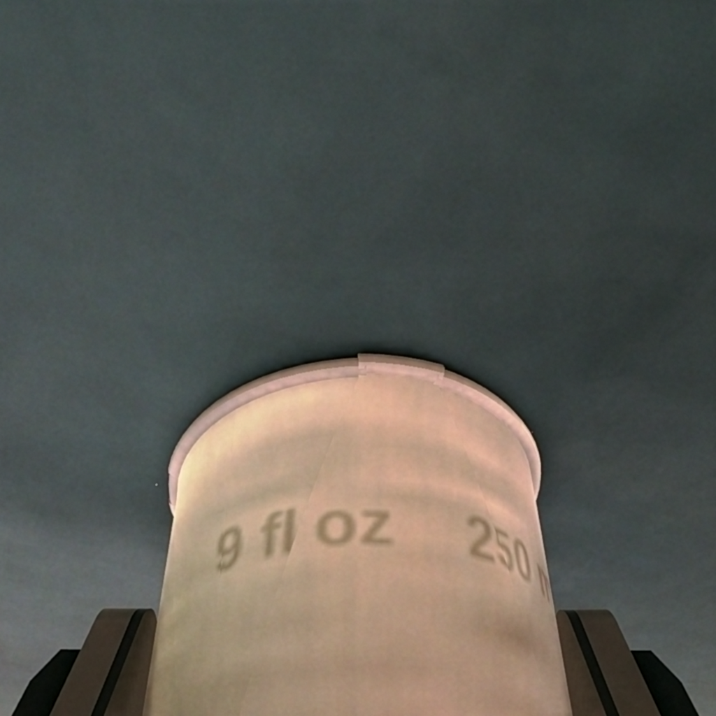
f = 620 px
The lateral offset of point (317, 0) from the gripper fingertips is 0.4 centimeters to the left.
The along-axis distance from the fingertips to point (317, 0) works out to 0.5 centimeters.
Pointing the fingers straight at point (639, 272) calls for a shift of 3.9 centimeters to the right and 5.7 centimeters up.
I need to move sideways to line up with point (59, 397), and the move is 4.8 centimeters to the left.
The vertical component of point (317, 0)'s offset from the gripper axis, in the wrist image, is 8.8 centimeters up.
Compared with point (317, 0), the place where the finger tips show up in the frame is lower.
